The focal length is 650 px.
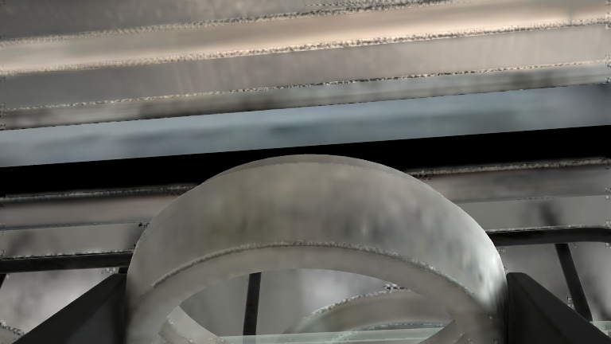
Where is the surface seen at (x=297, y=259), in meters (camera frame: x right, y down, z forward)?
(-0.001, 0.012, 0.087)

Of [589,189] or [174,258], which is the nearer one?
[174,258]

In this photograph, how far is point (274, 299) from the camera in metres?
0.26

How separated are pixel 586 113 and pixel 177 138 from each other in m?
0.15

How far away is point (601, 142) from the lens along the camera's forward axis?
0.688ft

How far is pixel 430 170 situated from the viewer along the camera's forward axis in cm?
21.0

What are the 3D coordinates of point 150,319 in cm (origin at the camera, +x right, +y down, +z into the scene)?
(-2.4, 2.2, 9.8)

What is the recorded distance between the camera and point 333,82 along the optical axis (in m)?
0.18

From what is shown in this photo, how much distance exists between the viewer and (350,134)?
238mm

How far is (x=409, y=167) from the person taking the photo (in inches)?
8.34

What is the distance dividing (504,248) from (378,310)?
0.183ft

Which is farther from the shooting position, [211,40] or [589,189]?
[589,189]

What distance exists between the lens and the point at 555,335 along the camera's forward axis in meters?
0.08

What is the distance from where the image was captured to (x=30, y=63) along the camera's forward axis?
18.0 cm

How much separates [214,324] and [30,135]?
0.11m

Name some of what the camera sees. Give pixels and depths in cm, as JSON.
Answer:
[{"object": "ring", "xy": [233, 219], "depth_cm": 8.9}]

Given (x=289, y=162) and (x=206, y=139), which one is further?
(x=206, y=139)

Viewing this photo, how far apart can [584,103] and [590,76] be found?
0.206 ft
